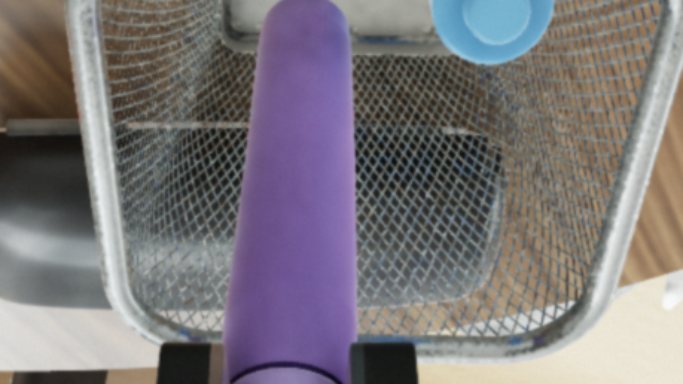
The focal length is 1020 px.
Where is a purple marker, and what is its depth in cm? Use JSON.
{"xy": [286, 319], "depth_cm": 11.8}
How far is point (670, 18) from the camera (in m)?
0.162
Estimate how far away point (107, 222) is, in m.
0.188
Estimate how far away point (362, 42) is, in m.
0.282
